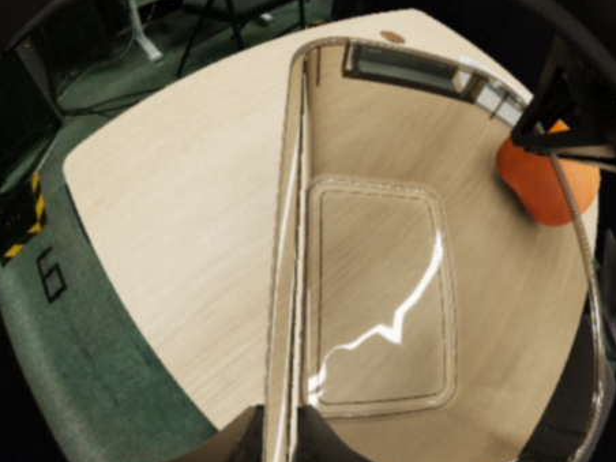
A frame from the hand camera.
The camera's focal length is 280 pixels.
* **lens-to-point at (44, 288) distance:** 66 cm
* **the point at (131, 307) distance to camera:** 19 cm
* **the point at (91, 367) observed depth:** 61 cm
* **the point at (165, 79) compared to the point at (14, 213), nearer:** the point at (14, 213)
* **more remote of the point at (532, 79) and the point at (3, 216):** the point at (532, 79)
